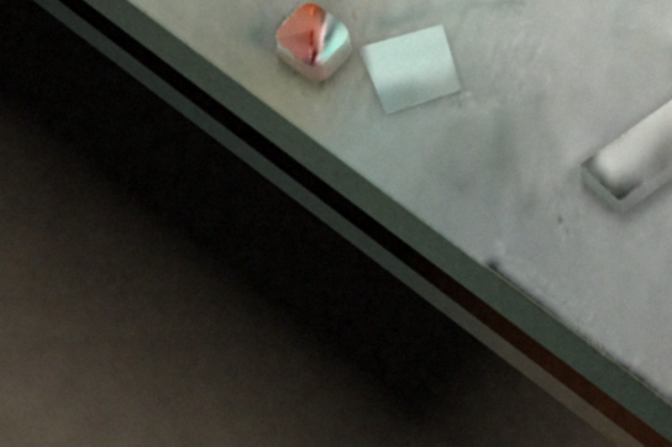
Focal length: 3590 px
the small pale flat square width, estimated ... 0.09 meters
